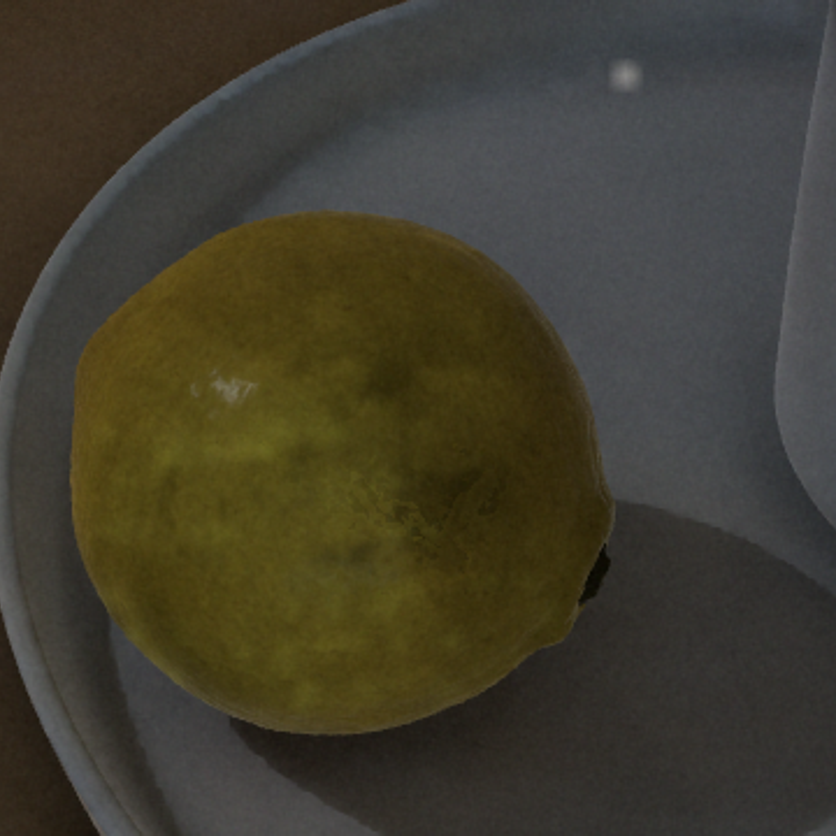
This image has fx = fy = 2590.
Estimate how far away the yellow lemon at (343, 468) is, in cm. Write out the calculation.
Physical size: about 6.6 cm
Opposite edges: (74, 534), (592, 408)
Size in pixels = sqrt((592 - 74)^2 + (534 - 408)^2) = 533 px
Depth = focal length * physical size / size in pixels = 2590 * 6.6 / 533 = 32.1 cm
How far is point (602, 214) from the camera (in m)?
0.43
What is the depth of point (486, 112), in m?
0.45
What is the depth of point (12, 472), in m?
0.36
